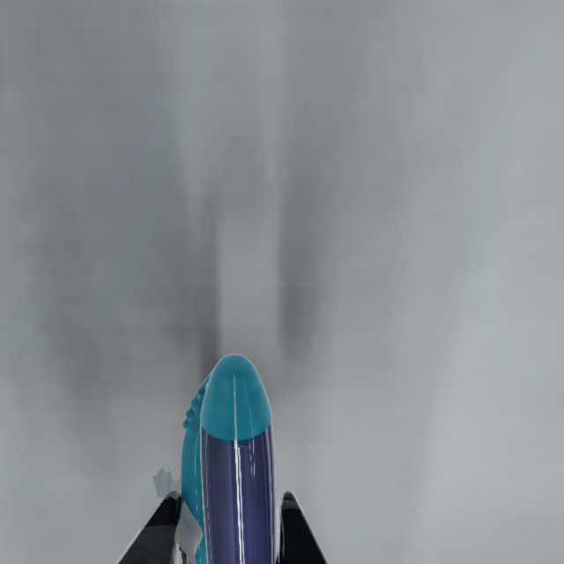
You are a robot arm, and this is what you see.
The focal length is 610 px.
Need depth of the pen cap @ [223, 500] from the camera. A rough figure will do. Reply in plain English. The pen cap @ [223, 500] is at a depth of 9 centimetres.
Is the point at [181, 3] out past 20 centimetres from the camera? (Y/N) N
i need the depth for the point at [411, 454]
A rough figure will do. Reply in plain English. The estimated depth of the point at [411, 454] from the camera is 13 centimetres.
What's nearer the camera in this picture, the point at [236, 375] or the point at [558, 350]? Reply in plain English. Comparing the point at [236, 375] with the point at [558, 350], the nearer to the camera is the point at [236, 375].
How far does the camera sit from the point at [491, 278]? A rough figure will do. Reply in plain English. The range from the camera to the point at [491, 278] is 12 centimetres.
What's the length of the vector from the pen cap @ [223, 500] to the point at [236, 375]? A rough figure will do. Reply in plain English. distance from the pen cap @ [223, 500] to the point at [236, 375] is roughly 2 centimetres
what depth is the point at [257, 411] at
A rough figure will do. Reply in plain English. Looking through the camera, the point at [257, 411] is about 9 centimetres away.
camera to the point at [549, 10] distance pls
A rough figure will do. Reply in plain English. The range from the camera to the point at [549, 10] is 10 centimetres.
